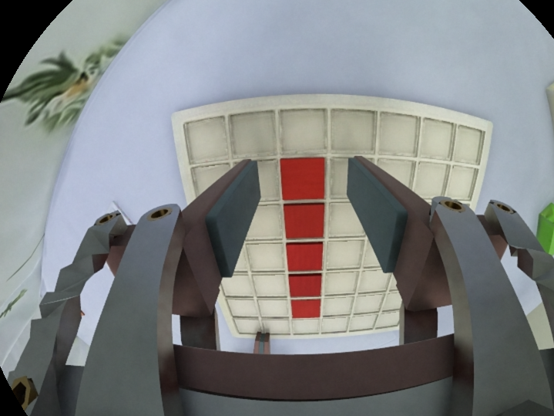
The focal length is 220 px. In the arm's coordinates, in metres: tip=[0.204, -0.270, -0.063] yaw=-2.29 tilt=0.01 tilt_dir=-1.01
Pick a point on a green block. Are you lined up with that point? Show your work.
Green block: at (545, 235)
Going straight down, the gripper lands at: (302, 165)
Gap right in the image ≈ 0.279 m
Gap up in the image ≈ -0.051 m
Image right, in the arm's axes = (cos(yaw), sin(yaw)) = (cos(-2.29), sin(-2.29)) = (-0.659, -0.752)
Image up, in the arm's axes = (-sin(yaw), cos(yaw)) = (0.752, -0.659)
Move = gap right × image right + gap up × image up = 0.279 × (-0.659, -0.752) + (-0.051) × (0.752, -0.659) = (-0.222, -0.176) m
Goal = tip + move = (0.204, -0.270) + (-0.222, -0.176) = (-0.018, -0.446) m
Length of the move = √((-0.222)² + (-0.176)²) = 0.283 m
Lined up (within 0.02 m)? 0.283 ≥ 0.02, so no
